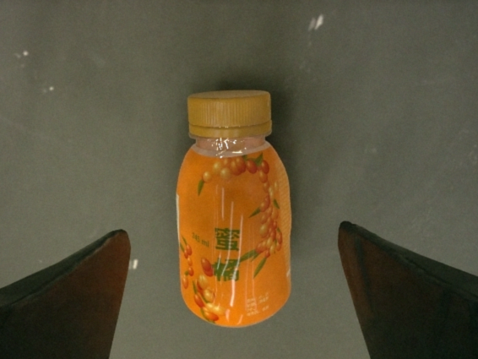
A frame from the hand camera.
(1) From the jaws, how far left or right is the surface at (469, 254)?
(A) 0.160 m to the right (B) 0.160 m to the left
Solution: A
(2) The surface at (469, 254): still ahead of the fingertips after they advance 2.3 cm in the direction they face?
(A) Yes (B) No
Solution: A
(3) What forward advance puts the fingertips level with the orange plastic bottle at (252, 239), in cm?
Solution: 0.7 cm
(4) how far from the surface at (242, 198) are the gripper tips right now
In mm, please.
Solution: 20 mm
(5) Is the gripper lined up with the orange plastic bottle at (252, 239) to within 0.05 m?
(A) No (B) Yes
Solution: B
